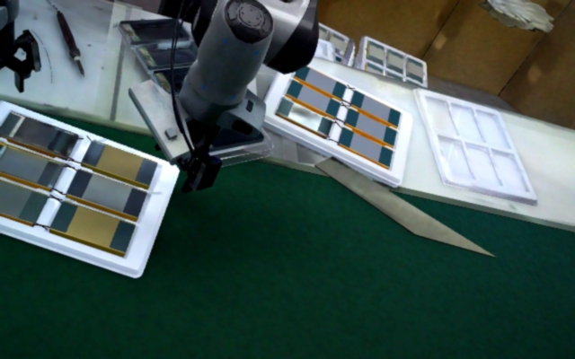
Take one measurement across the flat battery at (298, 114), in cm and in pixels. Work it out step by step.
Actual size: about 11.7 cm
Endpoints: (279, 105), (329, 130)
Size in the image = sqrt((329 - 279)^2 + (130 - 105)^2) = 56 px
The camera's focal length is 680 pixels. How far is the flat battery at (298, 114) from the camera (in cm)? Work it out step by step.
Distance from the camera = focal length * actual size / size in the image = 680 * 11.7 / 56 = 142.1 cm
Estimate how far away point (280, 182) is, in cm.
131.7
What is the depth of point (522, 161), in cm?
169.9
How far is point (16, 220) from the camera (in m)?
1.023
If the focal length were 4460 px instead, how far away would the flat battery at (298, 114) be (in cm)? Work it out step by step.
Distance from the camera = focal length * actual size / size in the image = 4460 * 11.7 / 56 = 931.8 cm
